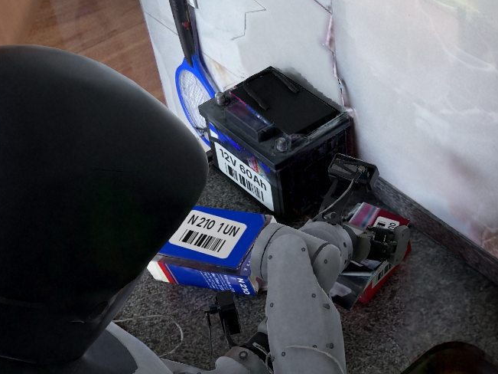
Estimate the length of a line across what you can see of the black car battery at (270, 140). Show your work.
Real size ≈ 23.5 cm
Edge pixels: (234, 186), (309, 91)
Apparent size = √((309 − 234)² + (186 − 91)²) = 121 px
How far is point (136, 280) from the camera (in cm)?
62.1
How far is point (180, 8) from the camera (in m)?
1.72
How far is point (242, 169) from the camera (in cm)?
149.9
